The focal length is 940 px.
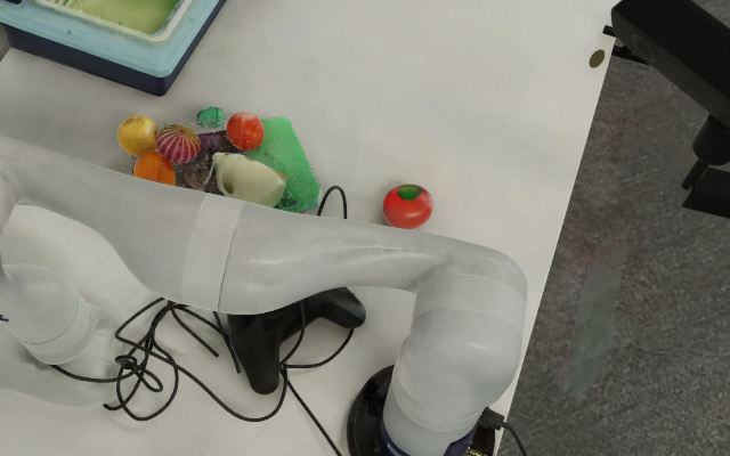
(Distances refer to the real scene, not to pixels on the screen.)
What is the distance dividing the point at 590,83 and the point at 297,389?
59.5cm

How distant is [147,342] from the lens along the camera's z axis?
103.8cm

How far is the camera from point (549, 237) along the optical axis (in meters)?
1.167

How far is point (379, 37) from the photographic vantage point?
1313mm

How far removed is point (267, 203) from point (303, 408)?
9.52 inches

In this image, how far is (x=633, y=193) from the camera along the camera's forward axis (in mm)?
2099

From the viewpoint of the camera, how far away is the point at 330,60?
4.217 ft

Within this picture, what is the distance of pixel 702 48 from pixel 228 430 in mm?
695

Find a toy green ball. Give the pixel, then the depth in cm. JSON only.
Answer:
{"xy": [216, 123], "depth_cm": 114.5}

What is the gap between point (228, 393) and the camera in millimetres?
1039

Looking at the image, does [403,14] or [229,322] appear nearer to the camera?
[229,322]

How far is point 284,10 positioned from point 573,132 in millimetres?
435

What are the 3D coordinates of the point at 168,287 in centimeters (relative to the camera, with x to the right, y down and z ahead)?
(-15.1, 4.6, 72.5)

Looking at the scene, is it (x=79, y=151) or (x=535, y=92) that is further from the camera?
(x=535, y=92)

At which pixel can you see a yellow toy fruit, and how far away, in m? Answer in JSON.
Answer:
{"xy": [132, 139], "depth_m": 1.119}

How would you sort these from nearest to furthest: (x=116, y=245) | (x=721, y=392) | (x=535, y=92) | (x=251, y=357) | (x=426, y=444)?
(x=116, y=245)
(x=426, y=444)
(x=251, y=357)
(x=535, y=92)
(x=721, y=392)

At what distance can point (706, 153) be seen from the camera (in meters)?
0.514

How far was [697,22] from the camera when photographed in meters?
0.494

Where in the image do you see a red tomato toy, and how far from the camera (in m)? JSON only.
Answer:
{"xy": [402, 214], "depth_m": 1.119}

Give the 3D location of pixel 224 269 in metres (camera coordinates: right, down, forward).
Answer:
(-0.107, 0.032, 0.713)
